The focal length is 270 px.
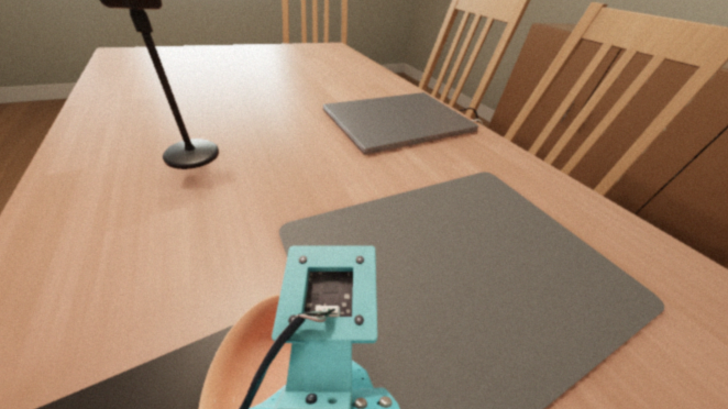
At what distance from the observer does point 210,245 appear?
0.334 meters

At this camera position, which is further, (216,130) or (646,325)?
(216,130)

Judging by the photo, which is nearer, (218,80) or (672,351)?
(672,351)

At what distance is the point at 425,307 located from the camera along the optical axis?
29.6 cm

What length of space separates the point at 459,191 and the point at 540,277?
171 millimetres

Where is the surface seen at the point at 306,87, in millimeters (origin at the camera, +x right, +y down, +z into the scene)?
(-158, -327, 741)

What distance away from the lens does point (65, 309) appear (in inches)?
10.47

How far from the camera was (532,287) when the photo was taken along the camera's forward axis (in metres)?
0.328

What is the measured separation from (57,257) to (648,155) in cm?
199.0

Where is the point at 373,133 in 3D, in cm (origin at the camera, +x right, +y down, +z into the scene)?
(2.1, -14.6, 54.7)

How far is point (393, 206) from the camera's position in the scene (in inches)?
16.16

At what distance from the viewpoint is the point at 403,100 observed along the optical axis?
0.691 meters

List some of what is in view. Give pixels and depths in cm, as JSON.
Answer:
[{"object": "laptop", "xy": [425, 114], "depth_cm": 63.8}]

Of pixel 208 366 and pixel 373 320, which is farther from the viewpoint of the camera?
pixel 208 366

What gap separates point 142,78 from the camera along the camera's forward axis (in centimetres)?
68.4

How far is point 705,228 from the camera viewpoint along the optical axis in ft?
3.904

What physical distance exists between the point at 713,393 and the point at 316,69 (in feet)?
3.234

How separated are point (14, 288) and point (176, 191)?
0.177m
